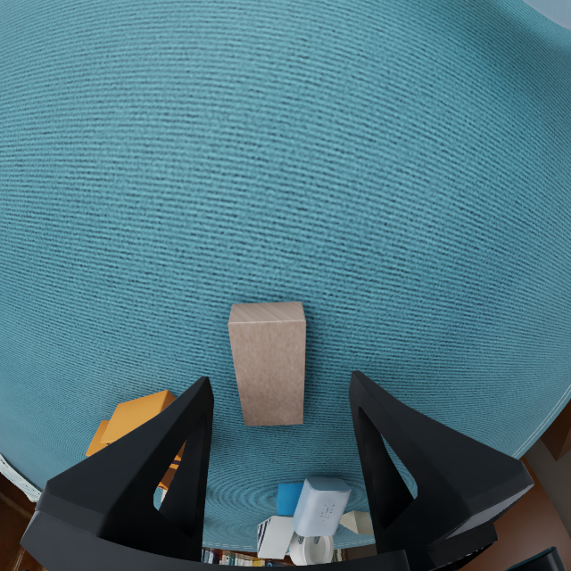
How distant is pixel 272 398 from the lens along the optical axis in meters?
0.110

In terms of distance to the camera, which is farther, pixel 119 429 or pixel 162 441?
pixel 119 429

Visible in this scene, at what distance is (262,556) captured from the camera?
18.6cm

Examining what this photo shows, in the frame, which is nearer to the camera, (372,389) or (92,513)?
(92,513)

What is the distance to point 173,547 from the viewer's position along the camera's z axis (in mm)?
48

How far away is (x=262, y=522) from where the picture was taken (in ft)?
0.706

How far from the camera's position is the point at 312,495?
0.483ft

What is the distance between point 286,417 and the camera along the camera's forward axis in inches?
4.56

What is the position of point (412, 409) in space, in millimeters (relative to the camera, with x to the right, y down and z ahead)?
(36, 36, 69)

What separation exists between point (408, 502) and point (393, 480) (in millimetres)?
11

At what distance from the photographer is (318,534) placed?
0.140 metres

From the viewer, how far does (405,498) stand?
0.071 meters

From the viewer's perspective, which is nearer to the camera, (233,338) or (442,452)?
(442,452)

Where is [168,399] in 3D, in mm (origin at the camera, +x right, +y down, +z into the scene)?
(-58, 56, 121)

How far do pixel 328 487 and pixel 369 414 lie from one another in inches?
4.68

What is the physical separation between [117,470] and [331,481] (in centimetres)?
17.3
